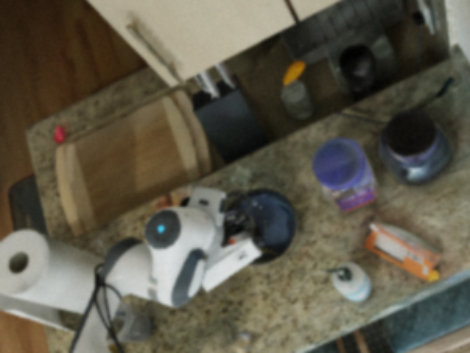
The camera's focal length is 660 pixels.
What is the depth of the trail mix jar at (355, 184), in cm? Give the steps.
Physical size ≈ 11.7 cm
Edges: (326, 199), (374, 175)
Size in pixels = sqrt((374 - 326)^2 + (199 - 175)^2) = 54 px
Distance = focal length * physical size / size in pixels = 660 * 11.7 / 54 = 143.0 cm
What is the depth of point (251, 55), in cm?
192.2
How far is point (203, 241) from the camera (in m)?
1.224
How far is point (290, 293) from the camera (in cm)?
152.3
